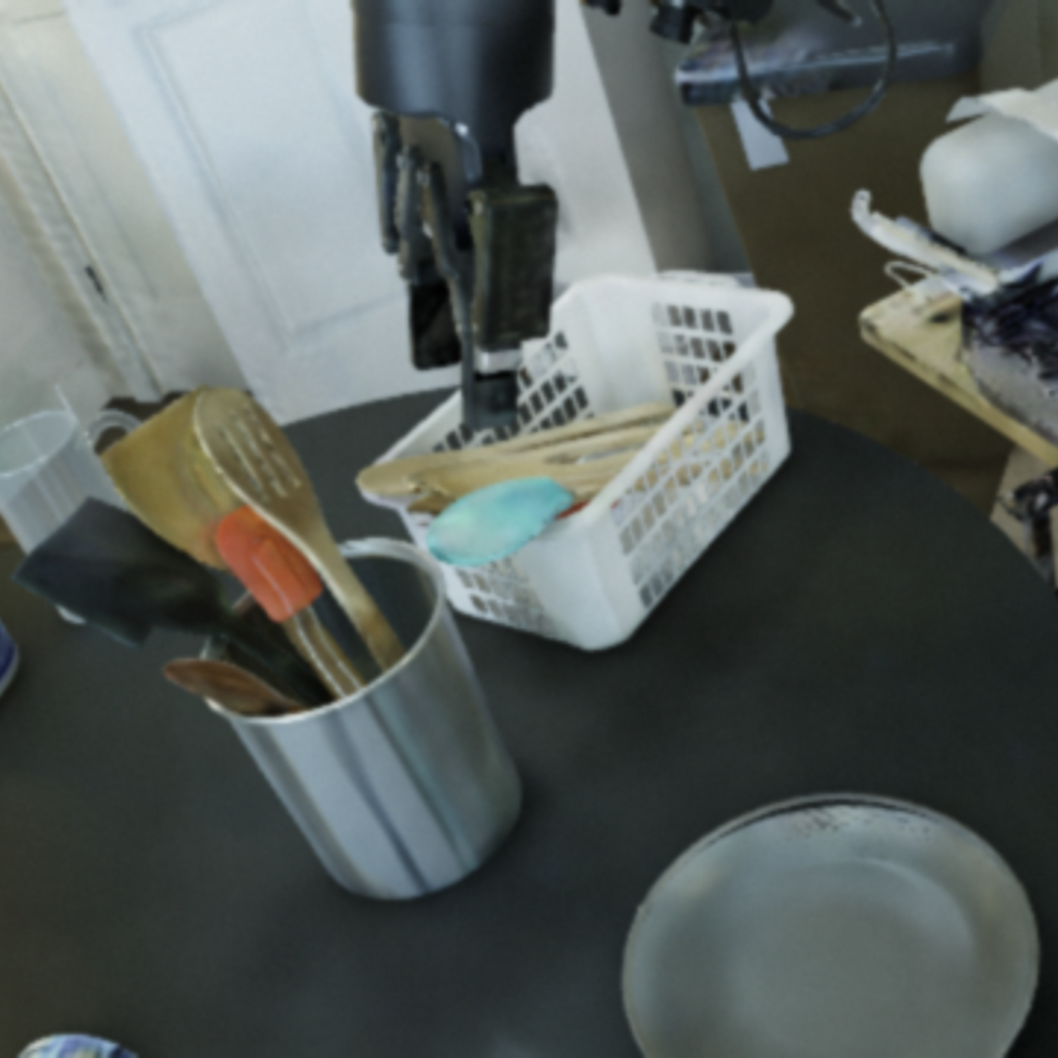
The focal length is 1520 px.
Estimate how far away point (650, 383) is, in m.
1.190
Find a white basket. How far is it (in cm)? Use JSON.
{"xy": [609, 592], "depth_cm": 97.5}
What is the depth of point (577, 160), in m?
2.440
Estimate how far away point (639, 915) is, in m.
0.788
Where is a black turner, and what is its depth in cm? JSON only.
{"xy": [89, 553], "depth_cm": 86.1}
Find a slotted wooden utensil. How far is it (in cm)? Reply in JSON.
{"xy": [268, 477], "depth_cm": 87.7}
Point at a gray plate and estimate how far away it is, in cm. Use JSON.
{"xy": [733, 971], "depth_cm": 77.3}
